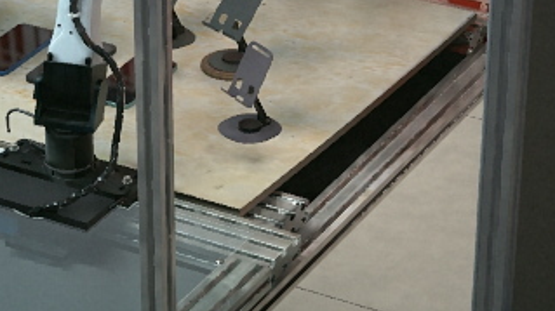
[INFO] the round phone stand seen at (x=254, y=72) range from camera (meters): 2.9
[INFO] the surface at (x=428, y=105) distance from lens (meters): 3.1
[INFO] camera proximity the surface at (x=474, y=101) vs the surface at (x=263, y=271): surface at (x=263, y=271)
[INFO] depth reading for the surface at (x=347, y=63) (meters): 3.1
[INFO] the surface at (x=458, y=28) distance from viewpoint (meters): 3.2
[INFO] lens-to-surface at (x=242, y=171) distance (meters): 2.8
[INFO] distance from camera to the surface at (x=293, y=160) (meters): 2.8
